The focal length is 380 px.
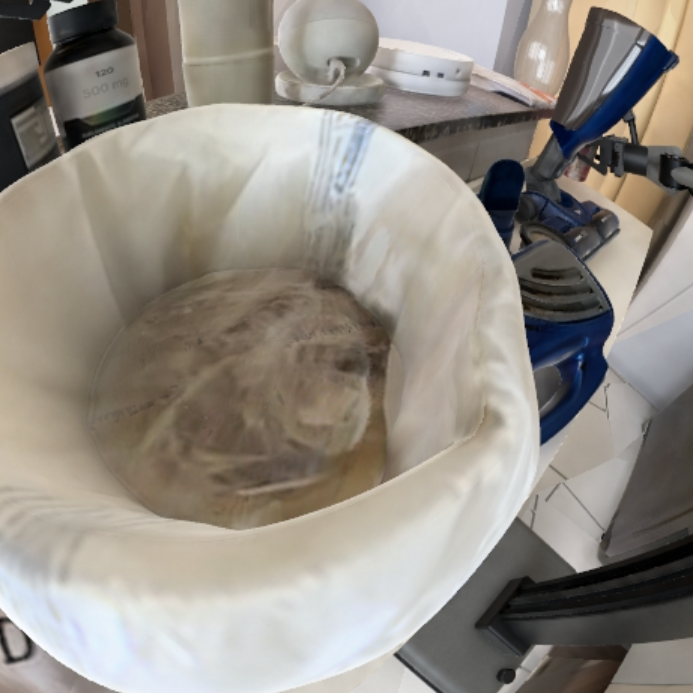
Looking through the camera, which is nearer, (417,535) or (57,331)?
(417,535)

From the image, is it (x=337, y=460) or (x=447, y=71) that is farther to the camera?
(x=447, y=71)

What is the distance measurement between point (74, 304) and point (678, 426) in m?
1.587

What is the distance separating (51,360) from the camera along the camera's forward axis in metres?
0.131

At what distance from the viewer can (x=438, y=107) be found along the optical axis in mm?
338

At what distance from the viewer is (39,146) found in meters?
0.146

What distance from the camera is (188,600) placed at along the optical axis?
0.138ft

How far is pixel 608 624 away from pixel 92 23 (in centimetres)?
83.6

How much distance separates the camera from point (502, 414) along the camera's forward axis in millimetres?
65

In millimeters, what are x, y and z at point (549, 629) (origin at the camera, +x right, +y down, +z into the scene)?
(380, 508, 493)

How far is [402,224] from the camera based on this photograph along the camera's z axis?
0.142 meters

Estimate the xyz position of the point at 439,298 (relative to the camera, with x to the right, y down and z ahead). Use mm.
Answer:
(31, -16, 124)

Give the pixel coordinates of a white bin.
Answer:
[232,178]

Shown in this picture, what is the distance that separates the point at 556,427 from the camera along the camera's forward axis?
25.0 centimetres

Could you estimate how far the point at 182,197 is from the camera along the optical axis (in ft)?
0.549

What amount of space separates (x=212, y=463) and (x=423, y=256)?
10.9 cm

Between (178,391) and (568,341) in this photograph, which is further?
(568,341)

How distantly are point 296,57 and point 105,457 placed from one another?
346mm
